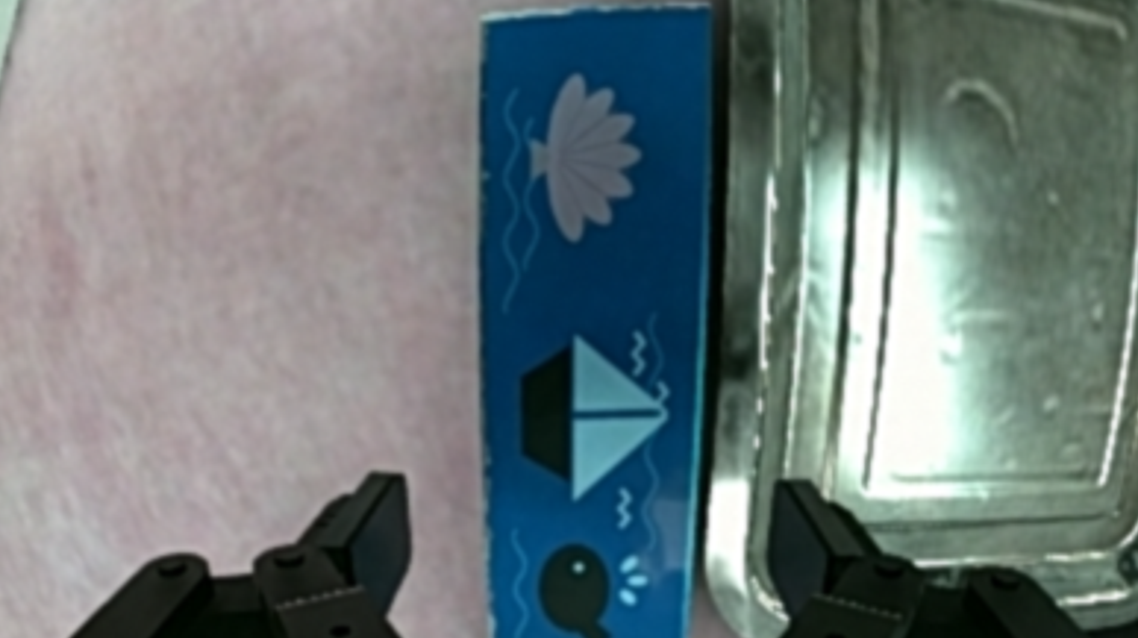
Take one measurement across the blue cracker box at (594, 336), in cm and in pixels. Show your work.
Actual size ~ 4.6 cm
Endpoints: (480, 336), (705, 336)
Size in the image = 705 - 480 = 225 px
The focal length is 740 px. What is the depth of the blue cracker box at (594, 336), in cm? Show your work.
Depth = focal length * actual size / size in the image = 740 * 4.6 / 225 = 15.1 cm
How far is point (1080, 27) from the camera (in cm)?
17.0
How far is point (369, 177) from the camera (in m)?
0.19
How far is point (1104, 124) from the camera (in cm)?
17.8
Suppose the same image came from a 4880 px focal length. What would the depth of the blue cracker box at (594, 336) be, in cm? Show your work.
Depth = focal length * actual size / size in the image = 4880 * 4.6 / 225 = 99.8 cm
